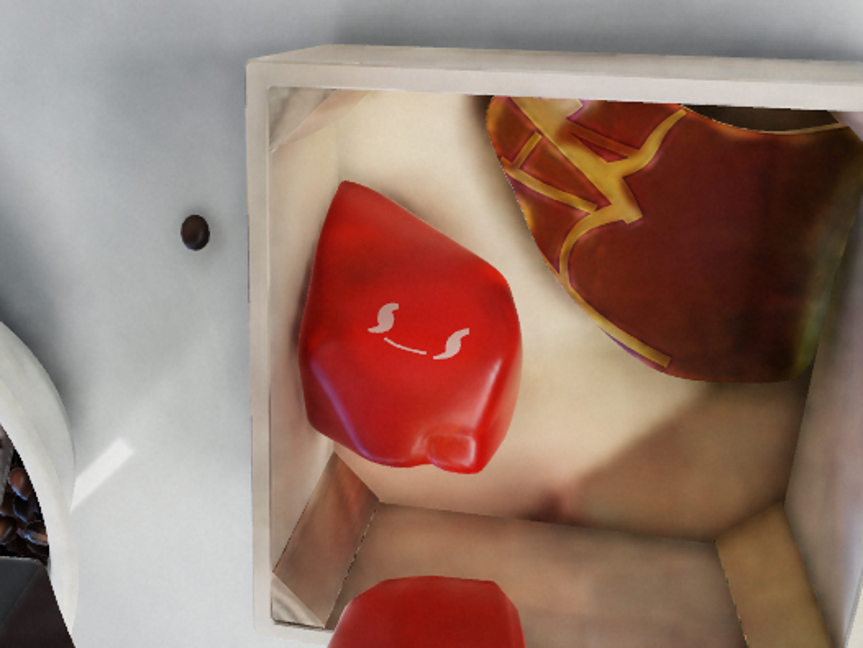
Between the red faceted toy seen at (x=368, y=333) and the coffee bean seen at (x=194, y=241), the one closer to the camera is the red faceted toy.
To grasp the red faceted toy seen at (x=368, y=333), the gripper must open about 5 cm.
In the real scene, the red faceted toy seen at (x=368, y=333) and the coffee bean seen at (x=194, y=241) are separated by 8 cm, point to point.
